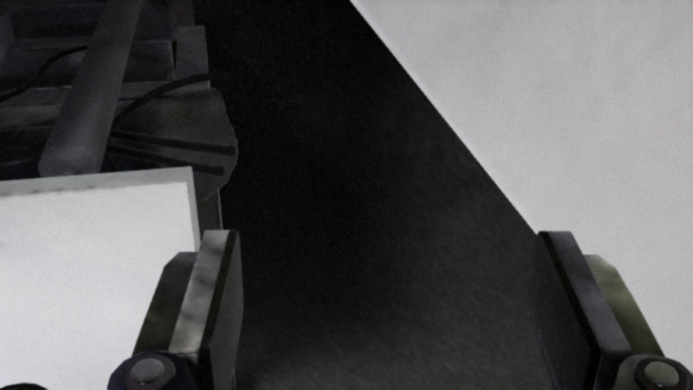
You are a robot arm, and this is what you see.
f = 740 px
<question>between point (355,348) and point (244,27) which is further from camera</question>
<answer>Point (355,348)</answer>
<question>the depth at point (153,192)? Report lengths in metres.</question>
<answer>Around 0.429 meters</answer>
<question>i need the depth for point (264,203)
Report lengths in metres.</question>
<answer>Around 1.302 meters</answer>
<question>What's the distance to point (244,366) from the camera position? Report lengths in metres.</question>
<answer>Around 1.464 meters</answer>
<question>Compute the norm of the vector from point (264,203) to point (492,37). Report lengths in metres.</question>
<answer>Around 1.056 meters</answer>
